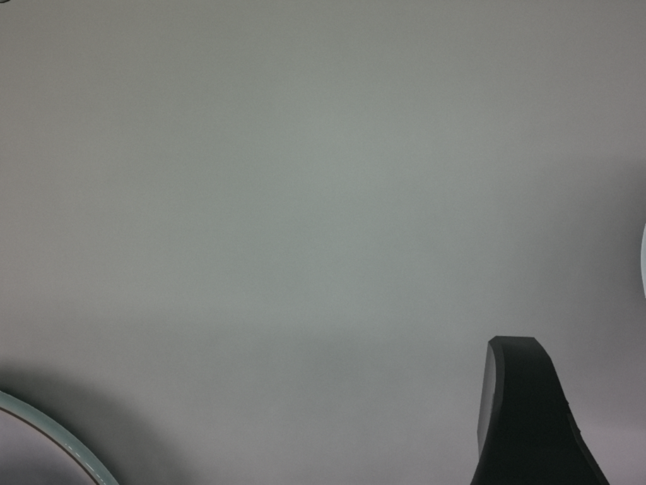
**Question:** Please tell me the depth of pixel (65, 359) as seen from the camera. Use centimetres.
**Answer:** about 26.7 centimetres

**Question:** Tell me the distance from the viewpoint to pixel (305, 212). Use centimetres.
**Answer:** about 26.3 centimetres

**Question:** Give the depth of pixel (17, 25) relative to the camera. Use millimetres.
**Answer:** about 268 millimetres

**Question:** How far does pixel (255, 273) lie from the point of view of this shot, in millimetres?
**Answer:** about 264 millimetres

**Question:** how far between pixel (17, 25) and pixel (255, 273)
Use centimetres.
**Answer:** about 12.1 centimetres

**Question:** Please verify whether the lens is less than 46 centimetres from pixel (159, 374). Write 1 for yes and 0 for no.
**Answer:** 1

